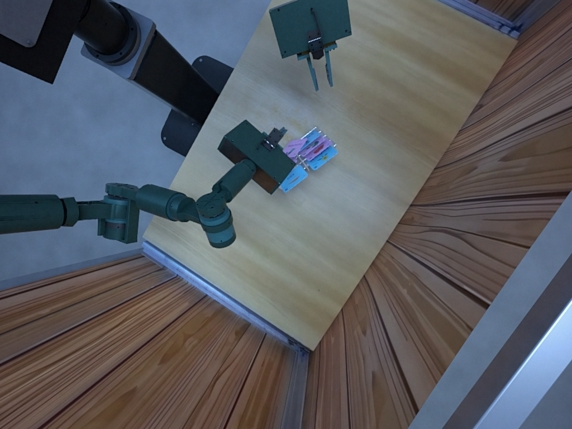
Input: Checking: how far is the surface at <104, 65> from my camera right now?
1) 196.5 cm
2) 68.2 cm
3) 115.8 cm
4) 333.6 cm
Output: 2)
Input: Which has the larger depth value, the surface at <535, 286> or the surface at <344, 230>?
1) the surface at <535, 286>
2) the surface at <344, 230>
Output: 1)
Input: Estimate the camera's range to the surface at <233, 194>.
1) 27.5 cm
2) 51.0 cm
Output: 2)
Input: Give me the range from the camera to the surface at <155, 8>.
1) 84.4 cm
2) 171.5 cm
Output: 2)
Input: The surface at <473, 67> or the surface at <232, 403>: which one is nearer the camera?
1) the surface at <473, 67>
2) the surface at <232, 403>
Output: 2)
